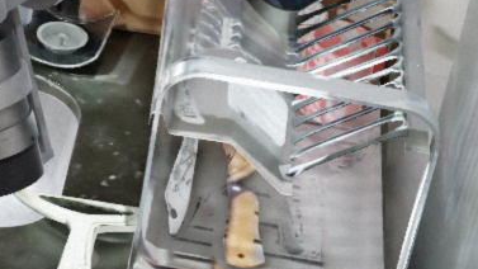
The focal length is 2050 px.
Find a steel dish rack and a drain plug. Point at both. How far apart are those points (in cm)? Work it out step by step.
Steel dish rack: at (344, 264), depth ~ 204.6 cm
Drain plug: at (62, 43), depth ~ 229.8 cm
Difference across the image ~ 38.9 cm
Depth difference = 229.8 - 204.6 = 25.2 cm
Straight-line distance = sqrt(difference across the image**2 + depth difference**2) = sqrt(38.9**2 + 25.2**2) = 46.3 cm
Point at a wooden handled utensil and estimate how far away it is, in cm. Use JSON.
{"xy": [240, 218], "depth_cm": 206.8}
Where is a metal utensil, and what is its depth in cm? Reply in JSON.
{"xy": [180, 197], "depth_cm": 207.5}
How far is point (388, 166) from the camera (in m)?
2.517
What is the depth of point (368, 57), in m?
2.210
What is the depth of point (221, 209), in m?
2.079
